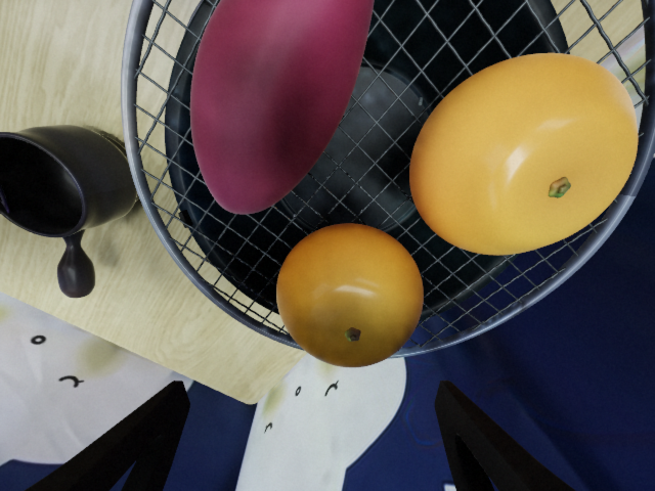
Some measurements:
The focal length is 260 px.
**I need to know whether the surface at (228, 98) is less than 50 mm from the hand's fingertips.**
no

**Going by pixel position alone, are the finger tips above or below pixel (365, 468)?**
above

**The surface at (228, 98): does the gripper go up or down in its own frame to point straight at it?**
up

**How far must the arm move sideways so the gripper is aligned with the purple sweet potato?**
left by 18 mm

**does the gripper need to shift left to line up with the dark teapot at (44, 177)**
yes

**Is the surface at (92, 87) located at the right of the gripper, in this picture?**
no

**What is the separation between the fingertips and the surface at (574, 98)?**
122 mm

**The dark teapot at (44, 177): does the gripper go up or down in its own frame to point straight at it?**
up

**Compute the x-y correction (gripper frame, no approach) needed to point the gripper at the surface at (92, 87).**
left by 246 mm, up by 124 mm

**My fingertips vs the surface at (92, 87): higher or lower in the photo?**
lower

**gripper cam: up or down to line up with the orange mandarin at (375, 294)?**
up

